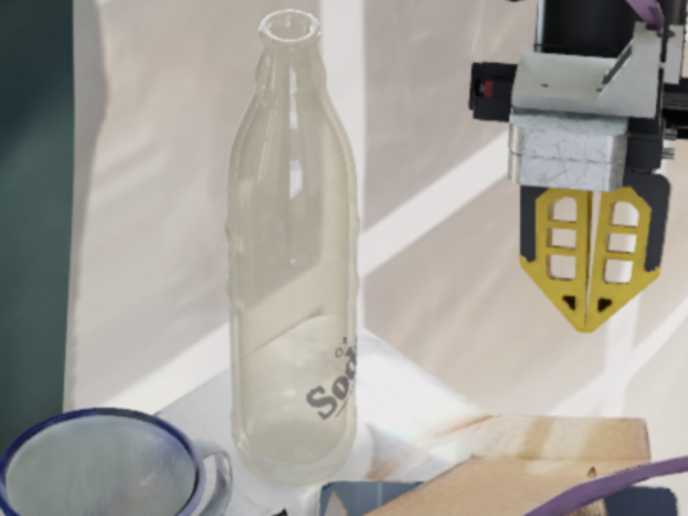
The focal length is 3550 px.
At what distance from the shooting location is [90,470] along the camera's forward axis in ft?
5.192

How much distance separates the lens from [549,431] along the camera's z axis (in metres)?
1.623

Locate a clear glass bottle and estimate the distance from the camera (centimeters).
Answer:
[286, 409], 160.4 centimeters

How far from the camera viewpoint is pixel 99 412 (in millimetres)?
1566

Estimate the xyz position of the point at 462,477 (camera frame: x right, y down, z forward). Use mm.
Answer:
(54, 100, 1613)

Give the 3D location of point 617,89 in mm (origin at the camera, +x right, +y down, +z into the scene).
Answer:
(97, -60, 1257)

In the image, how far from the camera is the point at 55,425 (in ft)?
5.122

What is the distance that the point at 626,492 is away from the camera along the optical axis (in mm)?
1624

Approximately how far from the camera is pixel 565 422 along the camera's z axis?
5.323ft

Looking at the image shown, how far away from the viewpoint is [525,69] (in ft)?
4.211

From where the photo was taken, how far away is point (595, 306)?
52.83 inches

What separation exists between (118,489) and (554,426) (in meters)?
0.202

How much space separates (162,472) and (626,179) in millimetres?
336
